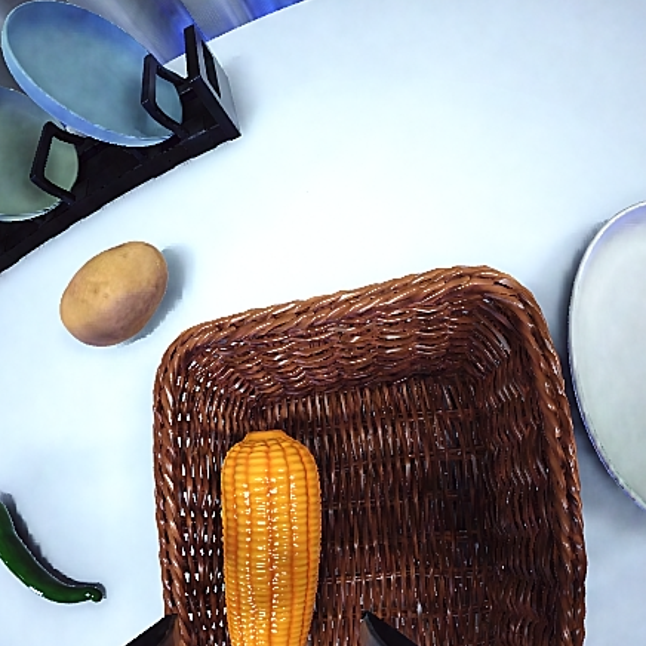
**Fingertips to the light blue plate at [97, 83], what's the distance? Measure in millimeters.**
415 mm

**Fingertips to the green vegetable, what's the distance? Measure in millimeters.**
270 mm

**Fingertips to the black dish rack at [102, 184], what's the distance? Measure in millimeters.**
384 mm

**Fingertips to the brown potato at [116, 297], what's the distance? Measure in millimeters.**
216 mm

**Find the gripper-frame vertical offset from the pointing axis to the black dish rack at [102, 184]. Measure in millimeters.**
251 mm up

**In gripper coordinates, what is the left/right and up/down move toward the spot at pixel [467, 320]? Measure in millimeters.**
91 mm right and 108 mm up

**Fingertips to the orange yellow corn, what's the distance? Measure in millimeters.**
45 mm

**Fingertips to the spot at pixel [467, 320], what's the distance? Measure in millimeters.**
153 mm

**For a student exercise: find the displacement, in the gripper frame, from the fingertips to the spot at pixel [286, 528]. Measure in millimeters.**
7 mm right, 17 mm up and 51 mm forward

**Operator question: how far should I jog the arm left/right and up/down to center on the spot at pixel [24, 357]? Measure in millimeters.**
244 mm left and 83 mm up

